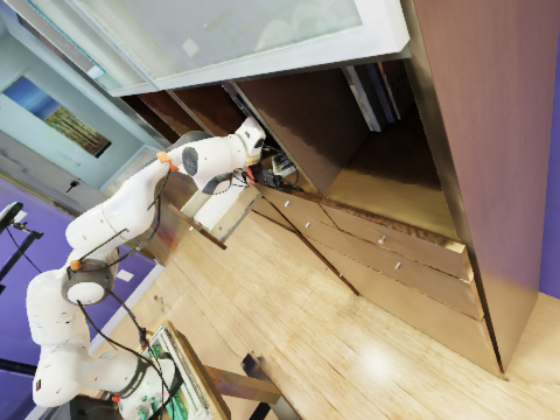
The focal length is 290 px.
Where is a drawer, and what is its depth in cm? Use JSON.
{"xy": [385, 257], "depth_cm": 74.6}
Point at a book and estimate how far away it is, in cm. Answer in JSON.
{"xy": [364, 84], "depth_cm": 65.3}
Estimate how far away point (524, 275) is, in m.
0.878
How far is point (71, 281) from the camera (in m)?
0.652
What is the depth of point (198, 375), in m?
1.066
